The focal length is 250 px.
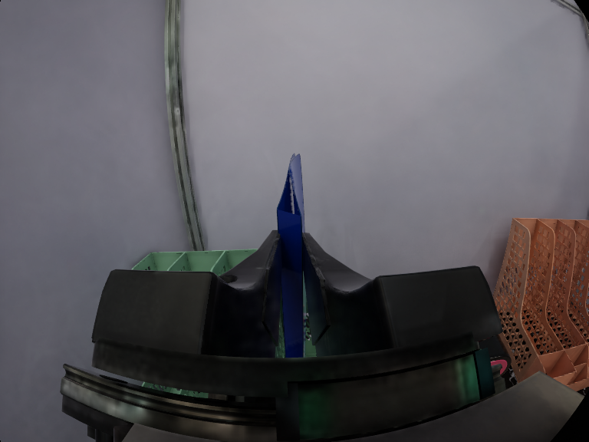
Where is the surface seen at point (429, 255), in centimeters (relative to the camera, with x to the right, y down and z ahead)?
(32.7, 8.4, 54.9)

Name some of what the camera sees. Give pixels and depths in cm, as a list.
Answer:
- blue folder (291, 299): 14.9 cm
- orange file rack (553, 246): 34.3 cm

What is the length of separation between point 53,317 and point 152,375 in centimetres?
37.1

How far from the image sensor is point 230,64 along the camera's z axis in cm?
46.2

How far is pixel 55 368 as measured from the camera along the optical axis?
0.619ft

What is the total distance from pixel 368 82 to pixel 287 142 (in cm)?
21.1

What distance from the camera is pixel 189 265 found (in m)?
0.440

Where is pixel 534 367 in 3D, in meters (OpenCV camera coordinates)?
(0.453, 0.277, 0.261)

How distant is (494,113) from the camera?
1.358ft

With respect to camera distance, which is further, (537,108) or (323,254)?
(537,108)

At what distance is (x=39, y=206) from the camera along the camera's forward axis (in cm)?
20.5

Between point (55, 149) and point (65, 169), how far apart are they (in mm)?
34

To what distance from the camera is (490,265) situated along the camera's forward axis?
1.749ft

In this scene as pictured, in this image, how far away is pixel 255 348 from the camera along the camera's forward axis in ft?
0.201

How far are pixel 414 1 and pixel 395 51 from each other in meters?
0.148

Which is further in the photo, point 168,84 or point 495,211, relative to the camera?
point 495,211

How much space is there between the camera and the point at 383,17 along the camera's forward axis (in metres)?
0.386

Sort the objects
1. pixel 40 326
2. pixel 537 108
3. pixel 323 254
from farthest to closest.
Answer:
pixel 537 108 → pixel 40 326 → pixel 323 254
